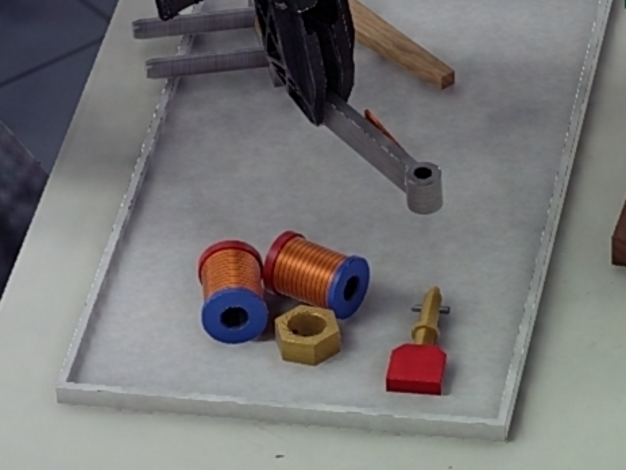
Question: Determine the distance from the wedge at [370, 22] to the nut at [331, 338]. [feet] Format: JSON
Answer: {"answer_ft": 0.8}

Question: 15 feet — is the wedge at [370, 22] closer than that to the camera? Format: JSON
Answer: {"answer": true}

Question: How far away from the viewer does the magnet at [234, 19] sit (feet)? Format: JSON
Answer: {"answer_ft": 7.6}

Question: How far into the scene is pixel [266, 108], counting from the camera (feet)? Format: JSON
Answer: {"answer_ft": 7.4}

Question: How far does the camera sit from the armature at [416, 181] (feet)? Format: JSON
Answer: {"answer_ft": 6.9}

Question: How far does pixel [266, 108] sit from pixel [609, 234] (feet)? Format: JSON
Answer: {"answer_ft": 0.6}

